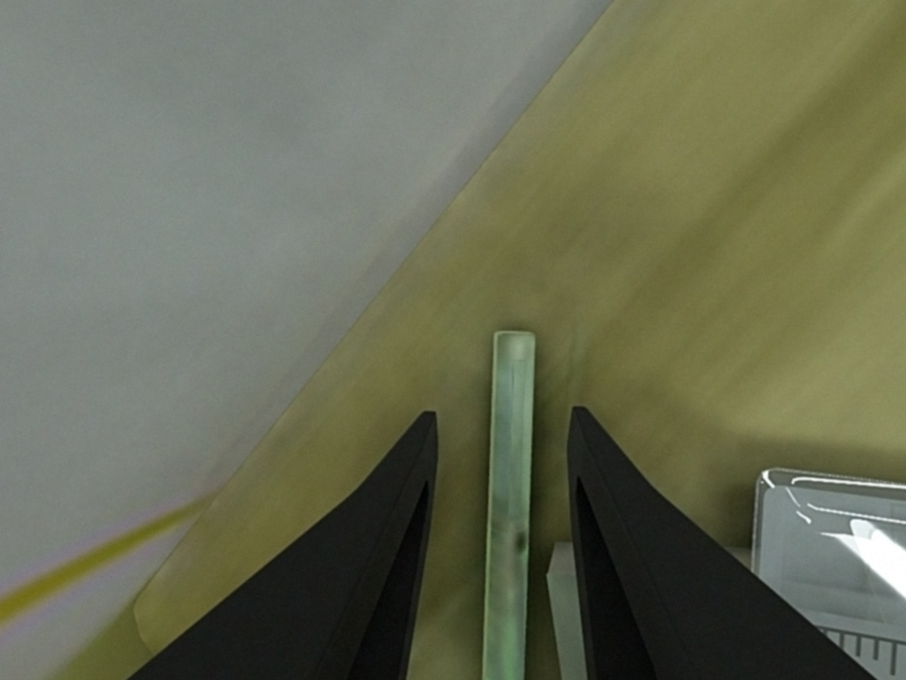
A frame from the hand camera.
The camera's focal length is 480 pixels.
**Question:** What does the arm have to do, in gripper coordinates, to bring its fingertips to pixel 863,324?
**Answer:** 9.1 centimeters right, 1.5 centimeters up, 2.2 centimeters forward

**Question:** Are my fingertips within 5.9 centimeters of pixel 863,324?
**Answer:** No

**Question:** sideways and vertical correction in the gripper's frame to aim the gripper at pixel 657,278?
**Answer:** 4.2 centimeters right, 2.0 centimeters up

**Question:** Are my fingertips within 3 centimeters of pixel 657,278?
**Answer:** No

